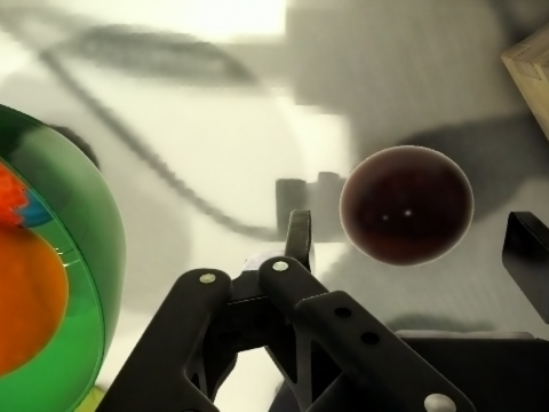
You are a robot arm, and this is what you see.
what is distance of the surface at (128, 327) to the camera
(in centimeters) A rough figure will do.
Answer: 27 centimeters
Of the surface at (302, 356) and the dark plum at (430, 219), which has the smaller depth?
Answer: The surface at (302, 356)
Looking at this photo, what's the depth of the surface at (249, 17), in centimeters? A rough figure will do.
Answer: 20 centimeters
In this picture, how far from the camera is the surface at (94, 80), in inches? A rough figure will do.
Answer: 9 inches
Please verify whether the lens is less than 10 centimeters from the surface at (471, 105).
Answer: Nope
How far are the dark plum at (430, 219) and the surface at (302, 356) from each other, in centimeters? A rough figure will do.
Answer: 9 centimeters
